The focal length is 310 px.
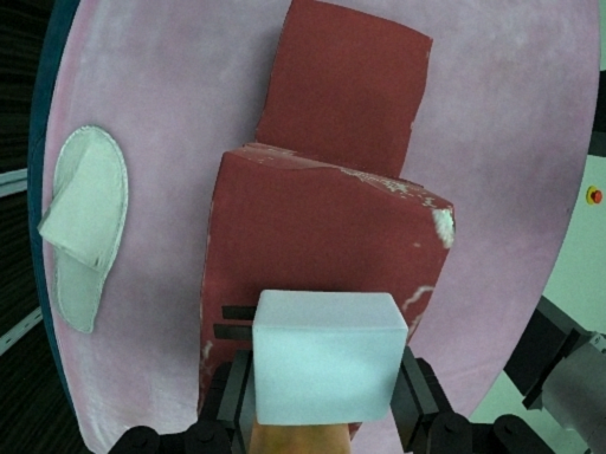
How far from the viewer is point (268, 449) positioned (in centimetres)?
12.2

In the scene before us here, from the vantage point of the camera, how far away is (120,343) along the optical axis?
0.346 meters

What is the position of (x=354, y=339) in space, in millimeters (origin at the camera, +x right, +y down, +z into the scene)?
(16, 35, 91)

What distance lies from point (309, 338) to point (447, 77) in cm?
28.7

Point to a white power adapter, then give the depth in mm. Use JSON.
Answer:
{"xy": [308, 370], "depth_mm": 95}

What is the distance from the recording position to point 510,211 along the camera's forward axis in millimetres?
299

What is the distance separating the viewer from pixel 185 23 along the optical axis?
0.790ft

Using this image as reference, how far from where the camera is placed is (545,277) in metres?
0.325

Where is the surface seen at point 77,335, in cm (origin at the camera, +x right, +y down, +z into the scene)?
(-32.9, 15.8, 34.5)

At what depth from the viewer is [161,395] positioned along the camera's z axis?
374 mm

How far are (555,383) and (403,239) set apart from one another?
50.5 cm

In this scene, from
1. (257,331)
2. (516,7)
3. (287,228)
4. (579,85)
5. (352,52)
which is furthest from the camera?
(579,85)

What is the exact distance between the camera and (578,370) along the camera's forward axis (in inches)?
12.63

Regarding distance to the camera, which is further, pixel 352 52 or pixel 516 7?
pixel 516 7

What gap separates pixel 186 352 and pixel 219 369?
295 millimetres

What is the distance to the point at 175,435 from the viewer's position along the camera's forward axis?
6.9cm

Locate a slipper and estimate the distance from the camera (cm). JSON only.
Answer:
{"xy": [76, 290], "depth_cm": 31.9}

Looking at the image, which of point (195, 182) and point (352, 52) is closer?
point (352, 52)

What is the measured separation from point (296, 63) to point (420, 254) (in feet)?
0.535
